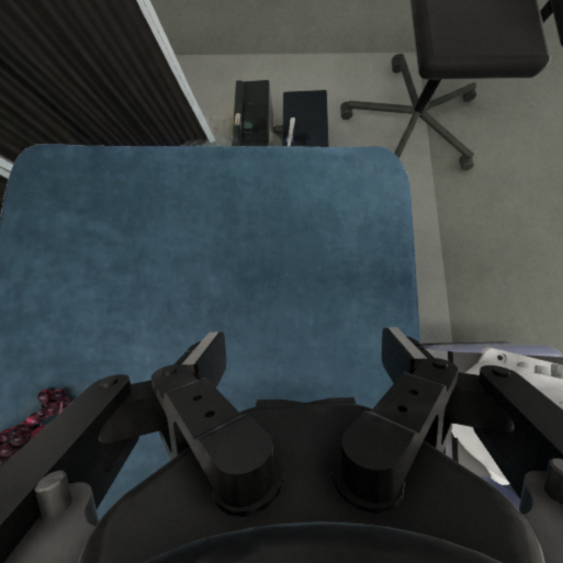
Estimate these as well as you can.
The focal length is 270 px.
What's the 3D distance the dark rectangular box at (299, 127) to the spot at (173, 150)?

The 3D distance between the dark rectangular box at (299, 127) and the spot at (173, 150) comes to 81.8cm.

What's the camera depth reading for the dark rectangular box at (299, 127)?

Relative to the camera, the dark rectangular box at (299, 127) sits at a depth of 114.1cm.

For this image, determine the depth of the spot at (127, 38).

The camera sees the spot at (127, 38) at a depth of 82.3cm.

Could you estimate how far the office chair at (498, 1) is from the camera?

The estimated depth of the office chair at (498, 1) from the camera is 79.3cm.

